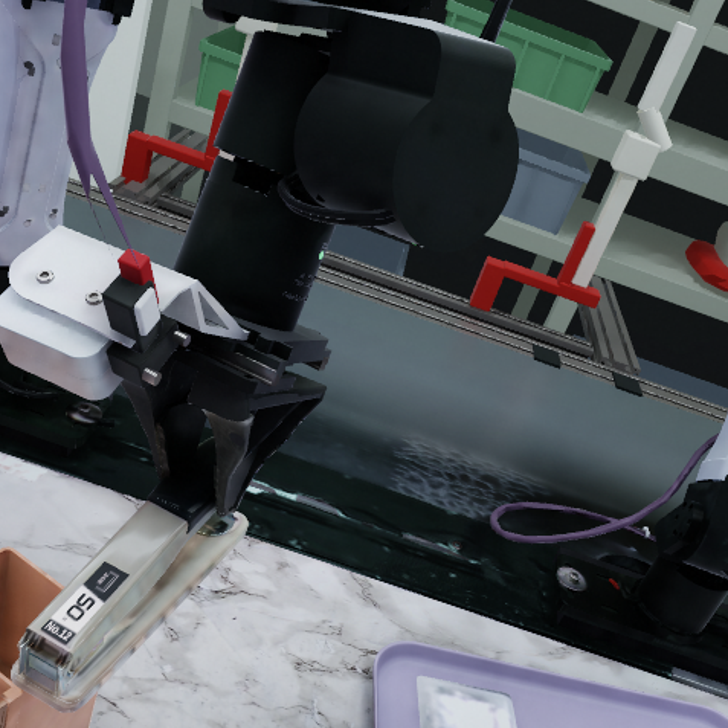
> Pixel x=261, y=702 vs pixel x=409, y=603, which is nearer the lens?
pixel x=261, y=702
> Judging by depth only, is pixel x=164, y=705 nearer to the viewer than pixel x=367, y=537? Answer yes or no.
Yes
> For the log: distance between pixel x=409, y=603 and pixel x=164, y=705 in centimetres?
22.1
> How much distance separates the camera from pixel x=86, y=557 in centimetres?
63.8
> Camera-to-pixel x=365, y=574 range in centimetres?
71.3
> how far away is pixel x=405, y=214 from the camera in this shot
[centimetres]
29.3
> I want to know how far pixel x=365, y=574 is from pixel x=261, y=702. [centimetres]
16.4
